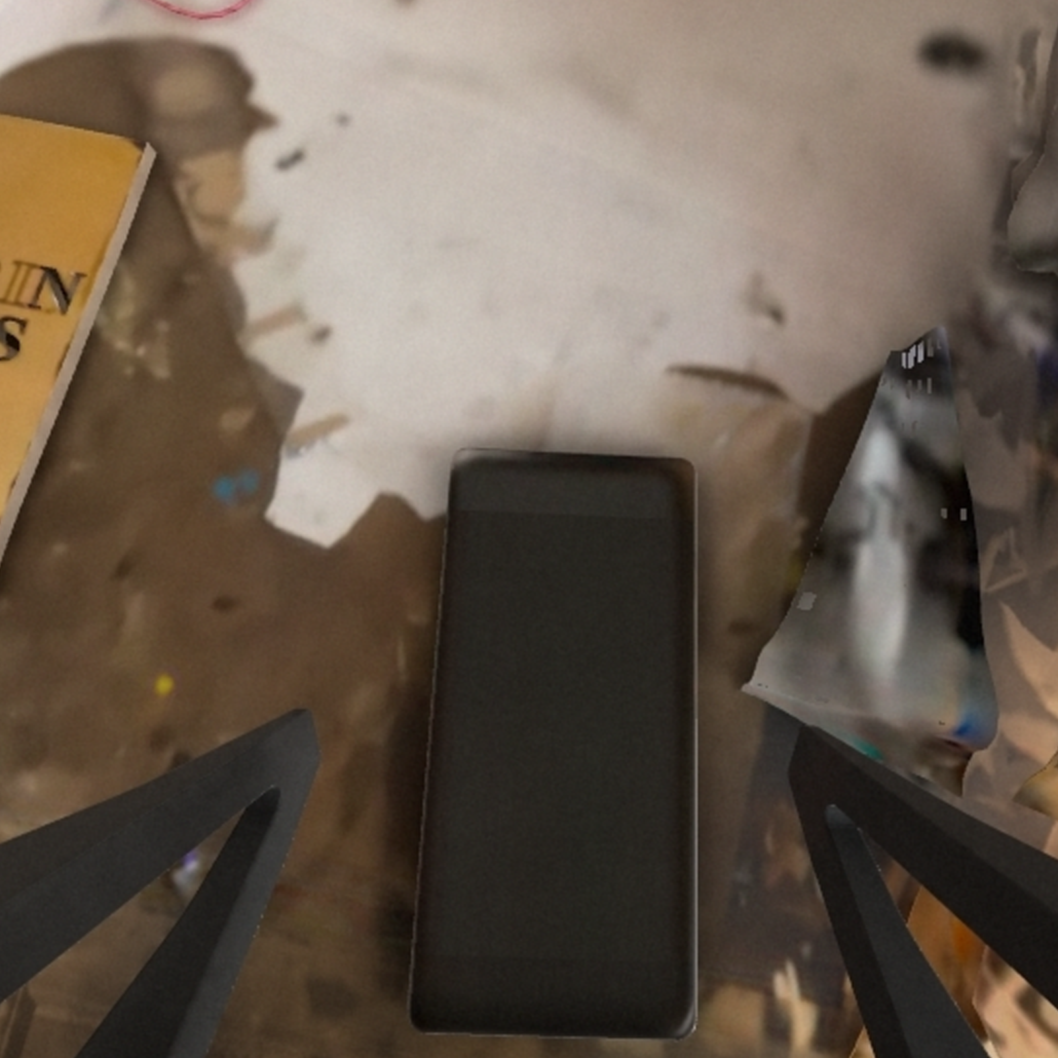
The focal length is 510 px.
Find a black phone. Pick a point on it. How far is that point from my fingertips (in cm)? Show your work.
Where the fingertips would meet: at (556, 741), depth ≈ 10.7 cm
Black phone: at (527, 585), depth ≈ 15.7 cm
Ahead = object depth − fingertip depth = 15.7 − 10.7 = 5.0 cm
Right of the fingertips ≈ -1.0 cm
Down from the fingertips ≈ -3.0 cm
Total distance = √(ahead² + right² + down²) = √(5.0² + (-1.0)² + (-3.0)²) = 5.9 cm
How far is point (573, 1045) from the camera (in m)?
0.150
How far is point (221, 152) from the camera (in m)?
0.194
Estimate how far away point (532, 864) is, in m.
0.145
